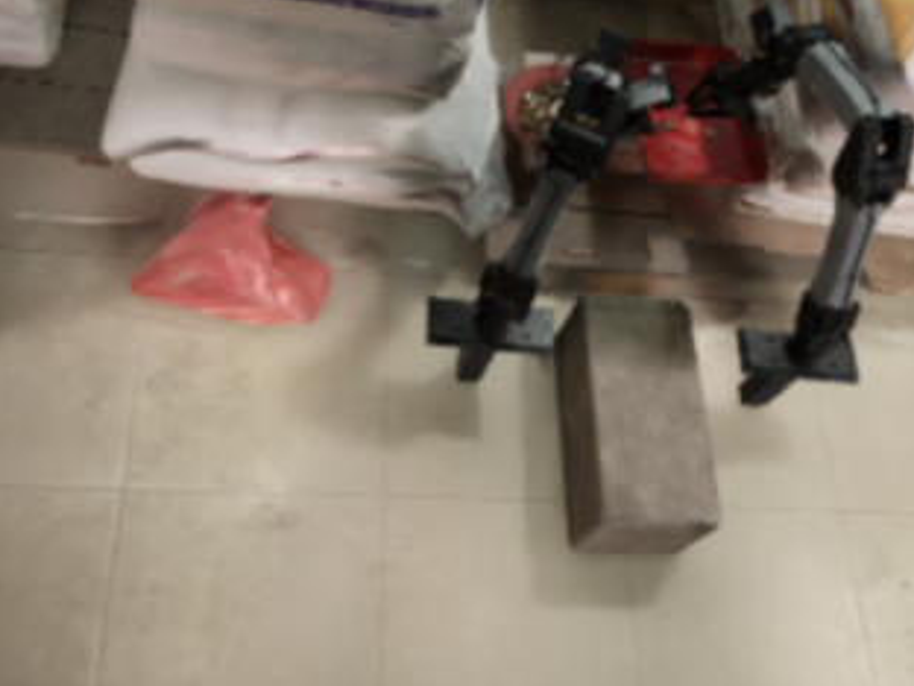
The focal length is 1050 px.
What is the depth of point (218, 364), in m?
1.784
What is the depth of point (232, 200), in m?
1.816
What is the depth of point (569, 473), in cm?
176.8
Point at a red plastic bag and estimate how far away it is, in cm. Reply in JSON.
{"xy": [232, 235], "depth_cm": 174.8}
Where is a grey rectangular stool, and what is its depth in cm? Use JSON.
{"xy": [643, 447], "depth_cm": 166.3}
